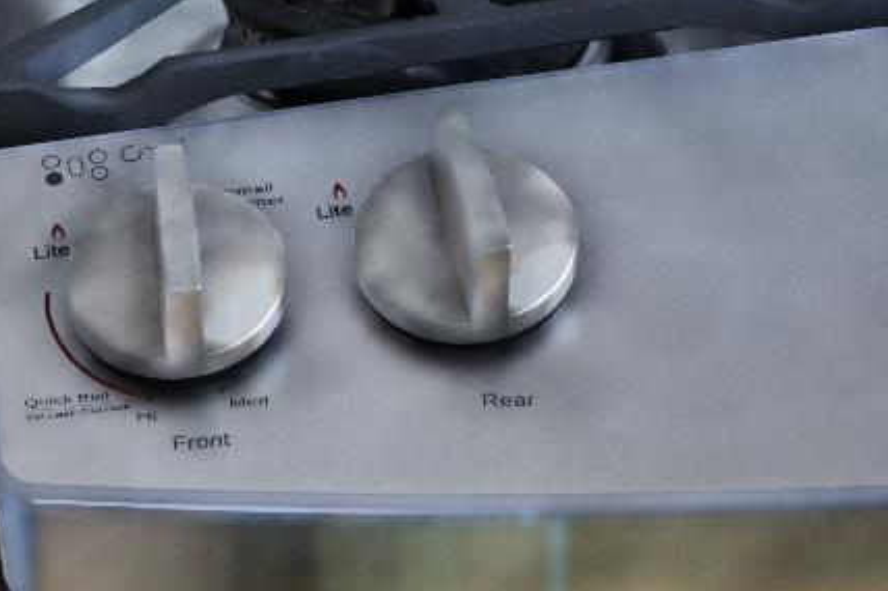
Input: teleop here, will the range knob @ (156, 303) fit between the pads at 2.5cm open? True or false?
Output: False.
